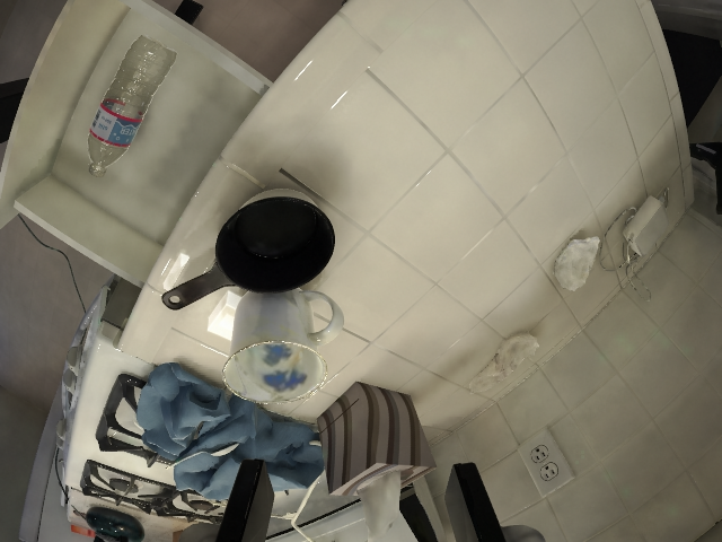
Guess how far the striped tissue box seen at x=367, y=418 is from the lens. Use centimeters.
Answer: Roughly 41.0 centimeters.
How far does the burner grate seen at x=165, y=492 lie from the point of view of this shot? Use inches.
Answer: Looks like 23.2 inches.
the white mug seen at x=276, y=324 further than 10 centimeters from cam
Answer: Yes
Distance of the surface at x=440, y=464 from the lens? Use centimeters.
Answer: 61.5 centimeters.
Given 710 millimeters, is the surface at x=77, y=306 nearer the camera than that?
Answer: No
